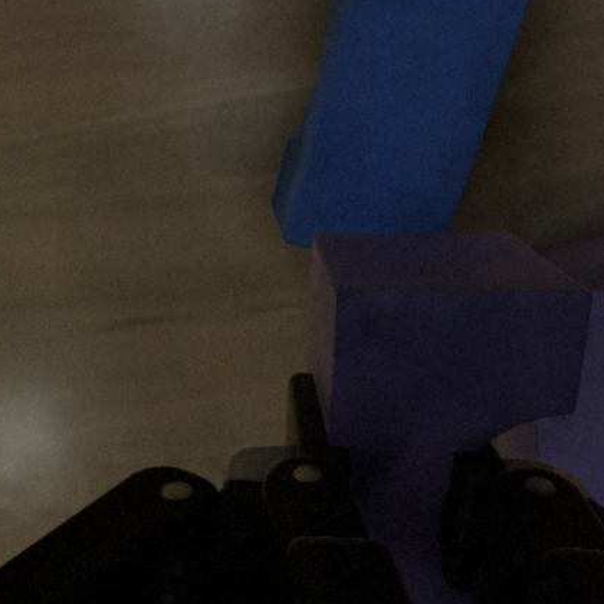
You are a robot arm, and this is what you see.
gripper line-up move for the small blue block at x=412, y=13:
right by 0.012 m, then up by 0.075 m
fingertip approach offset of the small blue block at x=412, y=13:
0.046 m
